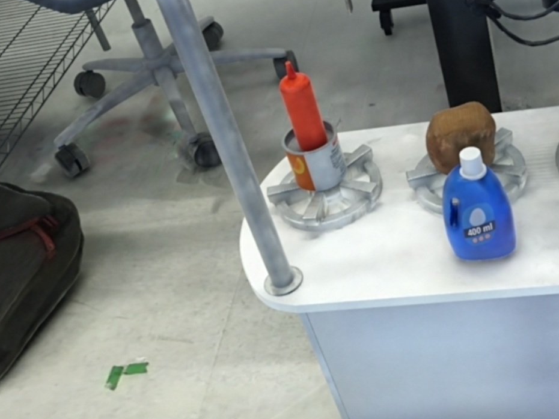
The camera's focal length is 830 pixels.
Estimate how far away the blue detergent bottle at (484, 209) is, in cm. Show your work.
Real size ≈ 6.9 cm
Edge pixels: (443, 216), (511, 205)
Size in the image = √((511 - 443)² + (216 - 205)²) = 69 px
Distance = focal length · real size / size in the image = 830 · 6.9 / 69 = 83.0 cm
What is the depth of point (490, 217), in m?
0.81
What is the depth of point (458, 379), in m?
0.94
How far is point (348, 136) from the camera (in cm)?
108.3
